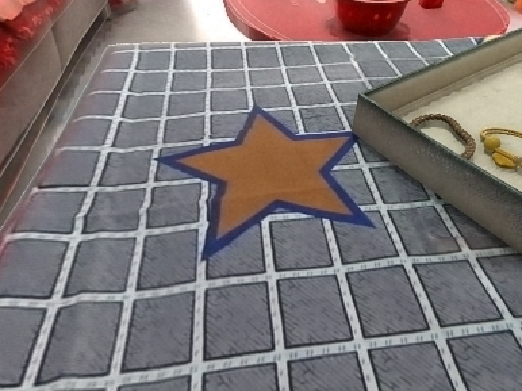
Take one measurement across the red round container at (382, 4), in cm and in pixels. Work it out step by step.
Actual size ≈ 14.0 cm
Edges: (334, 6), (406, 6)
Apparent size = 406 - 334 = 72 px
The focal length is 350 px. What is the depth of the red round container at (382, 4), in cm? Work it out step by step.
Depth = focal length * actual size / apparent size = 350 * 14.0 / 72 = 68.1 cm
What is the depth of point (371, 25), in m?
0.690
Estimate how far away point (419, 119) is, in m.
0.285
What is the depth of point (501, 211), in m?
0.204
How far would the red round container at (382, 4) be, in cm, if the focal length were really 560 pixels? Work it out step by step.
Depth = focal length * actual size / apparent size = 560 * 14.0 / 72 = 108.9 cm
